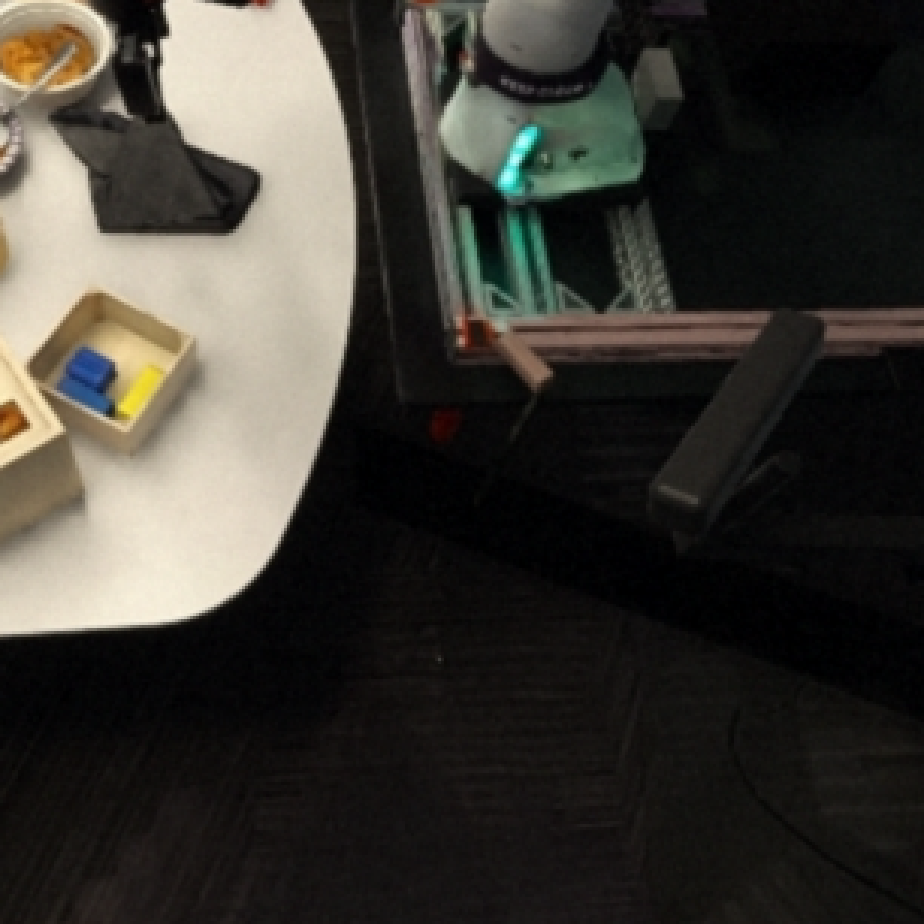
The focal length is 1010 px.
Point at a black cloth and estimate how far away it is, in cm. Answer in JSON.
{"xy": [182, 200], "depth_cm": 116.3}
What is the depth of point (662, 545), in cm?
187.5
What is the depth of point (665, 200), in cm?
114.7
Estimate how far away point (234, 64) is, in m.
1.303
